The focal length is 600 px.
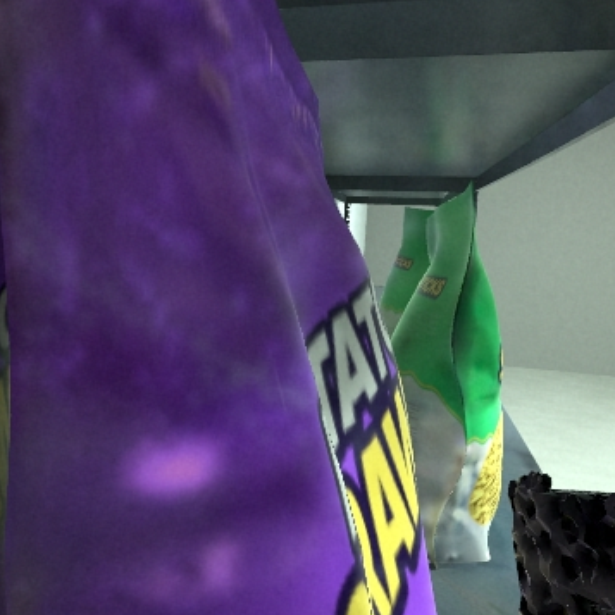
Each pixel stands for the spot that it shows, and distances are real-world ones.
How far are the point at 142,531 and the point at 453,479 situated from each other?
44.1 centimetres

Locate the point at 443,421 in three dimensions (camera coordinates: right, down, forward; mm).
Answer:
(99, 84, 474)

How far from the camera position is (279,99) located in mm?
151

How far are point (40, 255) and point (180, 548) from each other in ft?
0.135

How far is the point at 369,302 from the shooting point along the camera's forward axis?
0.158m

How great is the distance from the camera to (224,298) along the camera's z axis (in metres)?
0.074

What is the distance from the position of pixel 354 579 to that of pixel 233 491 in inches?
1.14

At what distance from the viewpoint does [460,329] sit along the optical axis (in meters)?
0.454

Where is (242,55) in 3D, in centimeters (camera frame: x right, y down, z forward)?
(-1.2, -4.7, 10.9)

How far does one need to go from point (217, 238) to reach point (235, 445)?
0.086ft

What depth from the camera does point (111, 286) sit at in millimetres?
57

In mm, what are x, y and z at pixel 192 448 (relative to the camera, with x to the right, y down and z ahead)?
(-14, 16, 69)

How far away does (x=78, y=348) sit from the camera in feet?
0.180

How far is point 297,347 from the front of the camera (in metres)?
0.090

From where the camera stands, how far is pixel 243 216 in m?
0.086

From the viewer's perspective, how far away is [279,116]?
14.7 cm

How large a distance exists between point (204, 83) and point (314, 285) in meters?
0.062
